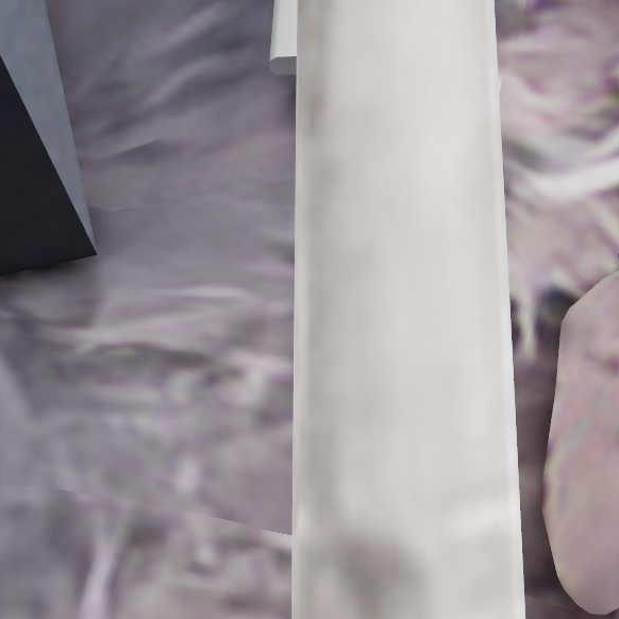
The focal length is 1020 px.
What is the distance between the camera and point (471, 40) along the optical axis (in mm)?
119

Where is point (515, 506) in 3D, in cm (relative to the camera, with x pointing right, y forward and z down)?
(2.1, 10.0, 2.0)

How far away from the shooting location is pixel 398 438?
10.2 centimetres

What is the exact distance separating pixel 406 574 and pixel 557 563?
87 mm

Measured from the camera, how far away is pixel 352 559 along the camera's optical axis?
99 millimetres

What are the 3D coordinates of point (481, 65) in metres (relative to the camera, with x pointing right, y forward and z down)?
(0.019, 0.118, -0.027)

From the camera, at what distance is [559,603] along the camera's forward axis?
0.19 m

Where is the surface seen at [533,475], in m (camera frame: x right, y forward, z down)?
(0.044, 0.195, 0.032)

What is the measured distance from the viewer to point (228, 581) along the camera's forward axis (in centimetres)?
18.3

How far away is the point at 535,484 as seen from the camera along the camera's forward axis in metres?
0.19

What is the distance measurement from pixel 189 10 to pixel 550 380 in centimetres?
11.4

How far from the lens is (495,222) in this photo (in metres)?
0.11

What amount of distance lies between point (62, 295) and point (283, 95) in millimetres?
64

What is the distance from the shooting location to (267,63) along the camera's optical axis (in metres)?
0.23

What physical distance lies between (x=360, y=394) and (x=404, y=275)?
0.54 inches

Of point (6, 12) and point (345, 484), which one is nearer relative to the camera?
point (345, 484)

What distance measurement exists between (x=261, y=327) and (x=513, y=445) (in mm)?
100

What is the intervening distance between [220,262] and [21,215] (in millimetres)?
40

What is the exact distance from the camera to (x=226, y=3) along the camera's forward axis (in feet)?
0.77
